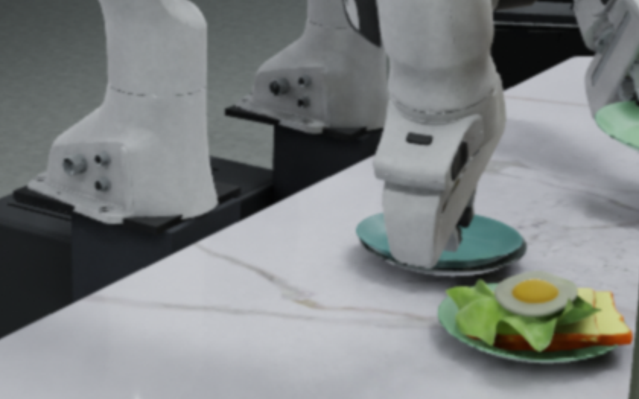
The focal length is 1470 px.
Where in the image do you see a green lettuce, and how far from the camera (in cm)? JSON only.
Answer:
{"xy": [480, 303], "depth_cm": 135.3}

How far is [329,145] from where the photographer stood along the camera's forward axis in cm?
203.0

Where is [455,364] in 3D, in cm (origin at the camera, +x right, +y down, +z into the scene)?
(12.4, 15.0, 133.8)

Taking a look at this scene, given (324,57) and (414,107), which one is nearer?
(414,107)

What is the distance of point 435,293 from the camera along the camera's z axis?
1.50 meters

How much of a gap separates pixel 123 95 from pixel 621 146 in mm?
739

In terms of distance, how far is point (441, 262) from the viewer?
1493 mm

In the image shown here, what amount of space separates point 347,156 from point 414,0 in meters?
0.92

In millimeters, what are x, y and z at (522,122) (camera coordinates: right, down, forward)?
(292, -110, 2112)

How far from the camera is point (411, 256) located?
119.3 centimetres

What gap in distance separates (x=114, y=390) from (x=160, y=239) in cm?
40.0

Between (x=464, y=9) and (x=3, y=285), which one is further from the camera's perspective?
(x=3, y=285)

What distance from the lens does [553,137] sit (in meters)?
2.04

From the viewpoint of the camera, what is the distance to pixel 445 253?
5.133 ft

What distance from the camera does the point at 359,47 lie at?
6.570 ft

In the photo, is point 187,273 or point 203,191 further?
point 203,191

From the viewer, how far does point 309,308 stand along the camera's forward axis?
144.7cm

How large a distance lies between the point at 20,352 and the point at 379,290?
373 mm
